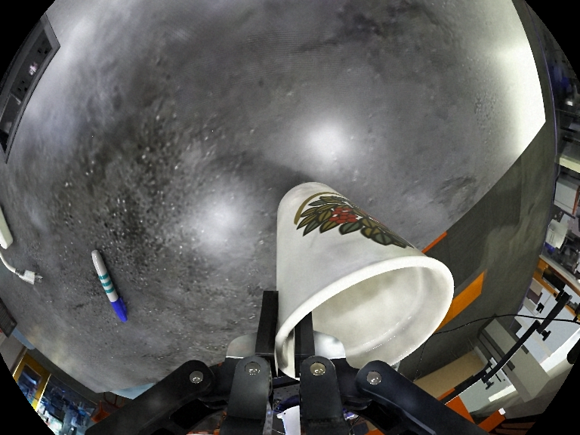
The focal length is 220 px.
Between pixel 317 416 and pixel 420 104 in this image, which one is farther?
pixel 420 104

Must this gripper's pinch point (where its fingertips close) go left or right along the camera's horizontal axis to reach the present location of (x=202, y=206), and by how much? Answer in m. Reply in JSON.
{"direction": "left", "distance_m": 0.095}

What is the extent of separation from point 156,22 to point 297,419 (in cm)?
79.9

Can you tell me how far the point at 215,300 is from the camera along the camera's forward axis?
0.29m

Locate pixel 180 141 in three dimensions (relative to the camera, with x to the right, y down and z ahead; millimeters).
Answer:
(-112, -78, 197)

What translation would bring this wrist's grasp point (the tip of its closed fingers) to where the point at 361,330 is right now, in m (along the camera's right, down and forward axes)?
(0.047, 0.027, 0.016)

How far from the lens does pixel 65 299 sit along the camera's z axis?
25.1cm

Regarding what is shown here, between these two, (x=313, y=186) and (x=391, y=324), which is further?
(x=313, y=186)

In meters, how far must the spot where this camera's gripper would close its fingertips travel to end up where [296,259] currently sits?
0.03

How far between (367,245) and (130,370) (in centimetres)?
64.4

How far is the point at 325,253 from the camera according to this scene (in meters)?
0.09

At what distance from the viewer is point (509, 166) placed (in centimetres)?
27.7

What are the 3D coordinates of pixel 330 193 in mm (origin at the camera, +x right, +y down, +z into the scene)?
(30, -17, 159)

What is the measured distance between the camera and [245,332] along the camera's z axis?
0.33 m

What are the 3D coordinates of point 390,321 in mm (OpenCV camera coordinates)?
(62, 64, 116)

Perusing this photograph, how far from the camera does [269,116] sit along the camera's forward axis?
0.20 metres

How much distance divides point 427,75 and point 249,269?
1.115 ft

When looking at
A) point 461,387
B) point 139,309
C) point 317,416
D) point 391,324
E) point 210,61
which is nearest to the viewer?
point 317,416

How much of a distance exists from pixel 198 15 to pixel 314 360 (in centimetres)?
28.5

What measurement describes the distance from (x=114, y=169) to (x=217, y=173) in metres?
0.13

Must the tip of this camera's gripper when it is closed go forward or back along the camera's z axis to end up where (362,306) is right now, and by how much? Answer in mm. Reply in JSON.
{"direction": "forward", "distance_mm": 30}

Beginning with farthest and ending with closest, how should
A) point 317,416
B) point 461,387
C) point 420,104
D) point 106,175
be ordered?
point 461,387 > point 420,104 > point 106,175 > point 317,416

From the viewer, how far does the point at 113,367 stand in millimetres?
355

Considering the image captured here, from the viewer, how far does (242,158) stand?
0.708ft

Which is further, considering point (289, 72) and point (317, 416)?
point (289, 72)

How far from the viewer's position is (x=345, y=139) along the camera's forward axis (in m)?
0.22

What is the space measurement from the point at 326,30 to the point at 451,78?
0.612ft
